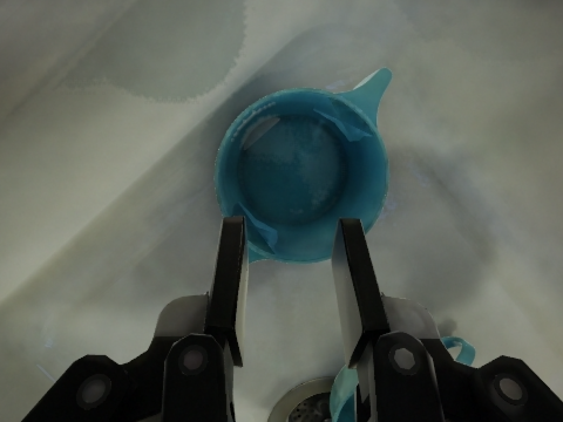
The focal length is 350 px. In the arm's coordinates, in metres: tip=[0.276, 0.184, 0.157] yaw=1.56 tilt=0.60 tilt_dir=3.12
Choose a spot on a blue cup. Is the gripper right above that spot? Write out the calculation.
Blue cup: pixel (319, 167)
Spot straight below the gripper: (278, 189)
Offset right in the picture ≈ 0.030 m
Offset up in the picture ≈ 0.016 m
Picture right, in the arm's axes = (cos(yaw), sin(yaw)) = (cos(1.56), sin(1.56)) = (0.011, 1.000)
Picture up, in the arm's axes = (-sin(yaw), cos(yaw)) = (-1.000, 0.011)
Move = offset right × picture right + offset up × picture up = 0.030 × (0.011, 1.000) + 0.016 × (-1.000, 0.011) = (-0.016, 0.030) m
Target = tip + move = (0.276, 0.184) + (-0.016, 0.030) = (0.260, 0.214) m
Length of the move = √((-0.016)² + 0.030²) = 0.034 m
Lined up (within 0.02 m)? 0.034 ≥ 0.02, so no
